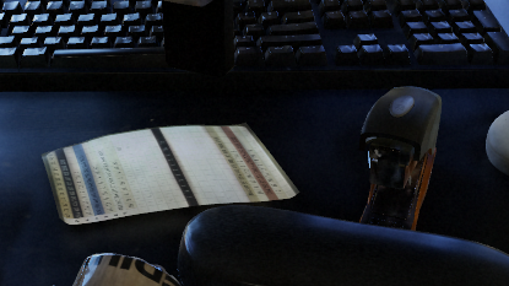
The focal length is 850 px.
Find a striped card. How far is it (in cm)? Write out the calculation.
Location: (103, 182)
Edges: (50, 183), (272, 156)
Apparent span = √((272 − 50)² + (183 − 156)²) = 224 px
Real span ≈ 14.9 cm
Distance from the camera = focal length × real span / apparent span = 850 × 14.9 / 224 = 56.5 cm
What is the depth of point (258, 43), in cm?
67.7
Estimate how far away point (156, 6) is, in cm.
74.4
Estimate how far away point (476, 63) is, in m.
0.645
